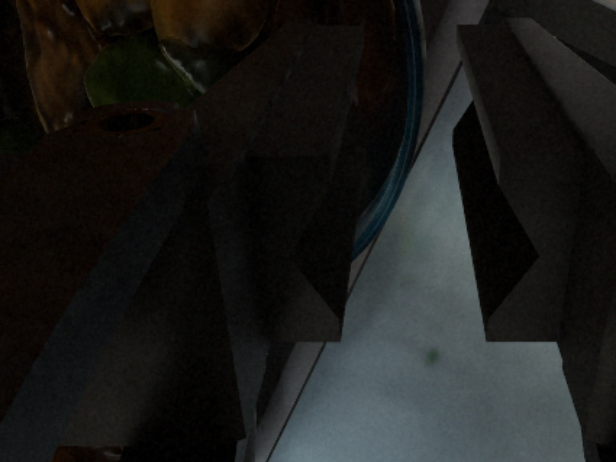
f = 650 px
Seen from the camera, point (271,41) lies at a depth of 9.4 cm.
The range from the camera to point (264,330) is 6.7 cm.
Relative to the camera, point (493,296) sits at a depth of 6.6 cm.
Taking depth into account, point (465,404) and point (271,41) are 15.9 cm apart.
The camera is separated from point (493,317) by 6.4 cm.
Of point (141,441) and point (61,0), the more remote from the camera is point (61,0).
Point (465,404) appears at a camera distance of 21.4 cm.
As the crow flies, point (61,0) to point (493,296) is 10.9 cm.
